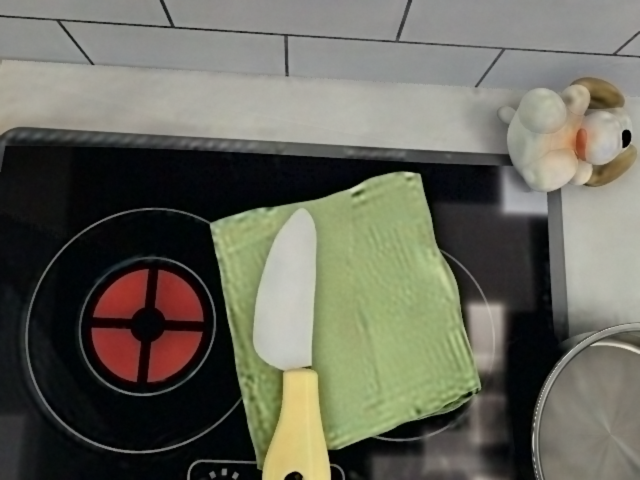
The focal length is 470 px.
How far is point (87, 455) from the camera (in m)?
0.201
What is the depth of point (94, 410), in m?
0.205
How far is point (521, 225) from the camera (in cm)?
22.8
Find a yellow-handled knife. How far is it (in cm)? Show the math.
Location: (282, 283)
Endpoints: (281, 228), (295, 470)
Span in pixels = sqrt((295 - 281)^2 + (470 - 228)^2) = 242 px
Physical span ≈ 10.0 cm
Depth = focal length * physical span / span in pixels = 470 * 10.0 / 242 = 19.4 cm
